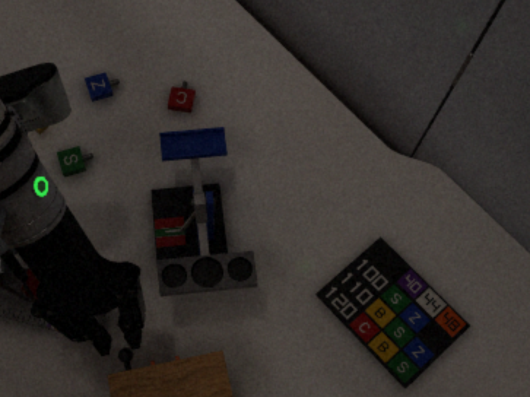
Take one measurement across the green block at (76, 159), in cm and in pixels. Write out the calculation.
Physical size ~ 3.5 cm
Edges: (60, 164), (93, 155)
Size in pixels = sqrt((93 - 60)**2 + (164 - 155)**2) = 34 px
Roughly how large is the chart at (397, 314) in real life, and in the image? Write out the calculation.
Physical size ~ 12.0 cm
Edges: (349, 264), (437, 357)
Size in pixels = sqrt((437 - 349)**2 + (357 - 264)**2) = 128 px
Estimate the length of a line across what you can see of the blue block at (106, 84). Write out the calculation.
Physical size ~ 3.6 cm
Edges: (87, 90), (119, 81)
Size in pixels = sqrt((119 - 87)**2 + (90 - 81)**2) = 33 px
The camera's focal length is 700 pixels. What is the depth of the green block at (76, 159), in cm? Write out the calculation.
Distance = focal length * physical size / size in pixels = 700 * 3.5 / 34 = 72.1 cm
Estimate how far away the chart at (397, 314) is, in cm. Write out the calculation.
Distance = focal length * physical size / size in pixels = 700 * 12.0 / 128 = 65.6 cm
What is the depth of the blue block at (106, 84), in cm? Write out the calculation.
Distance = focal length * physical size / size in pixels = 700 * 3.6 / 33 = 76.4 cm
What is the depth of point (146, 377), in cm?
58.1
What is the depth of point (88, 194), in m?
0.719
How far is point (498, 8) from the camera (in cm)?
54.8
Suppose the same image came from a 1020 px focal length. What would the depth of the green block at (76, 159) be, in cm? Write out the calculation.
Distance = focal length * physical size / size in pixels = 1020 * 3.5 / 34 = 105.0 cm
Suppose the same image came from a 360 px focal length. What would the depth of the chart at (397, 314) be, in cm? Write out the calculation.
Distance = focal length * physical size / size in pixels = 360 * 12.0 / 128 = 33.8 cm
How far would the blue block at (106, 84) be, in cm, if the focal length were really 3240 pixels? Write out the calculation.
Distance = focal length * physical size / size in pixels = 3240 * 3.6 / 33 = 353.5 cm
